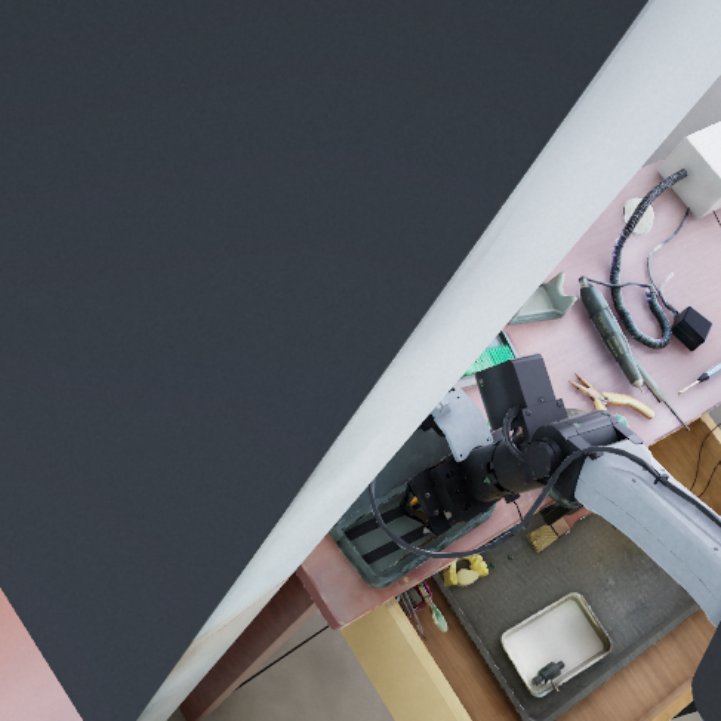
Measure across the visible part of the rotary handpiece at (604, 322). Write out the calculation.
True span ≈ 18.7 cm
Edges: (581, 277), (642, 395)
Span in the image = √((642 - 581)² + (395 - 277)²) = 133 px
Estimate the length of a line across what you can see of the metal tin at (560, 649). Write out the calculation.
True span ≈ 9.5 cm
Edges: (537, 611), (575, 674)
Span in the image = √((575 - 537)² + (674 - 611)²) = 74 px
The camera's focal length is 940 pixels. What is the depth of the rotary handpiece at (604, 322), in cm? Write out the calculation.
Distance = focal length · true span / span in the image = 940 · 18.7 / 133 = 132.2 cm
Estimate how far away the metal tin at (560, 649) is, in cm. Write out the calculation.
Distance = focal length · true span / span in the image = 940 · 9.5 / 74 = 120.7 cm
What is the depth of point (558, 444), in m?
0.832
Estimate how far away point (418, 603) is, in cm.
119.8
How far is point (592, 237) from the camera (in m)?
1.385
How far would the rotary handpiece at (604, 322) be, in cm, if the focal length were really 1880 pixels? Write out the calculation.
Distance = focal length · true span / span in the image = 1880 · 18.7 / 133 = 264.3 cm
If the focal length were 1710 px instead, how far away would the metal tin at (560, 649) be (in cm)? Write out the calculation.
Distance = focal length · true span / span in the image = 1710 · 9.5 / 74 = 219.5 cm
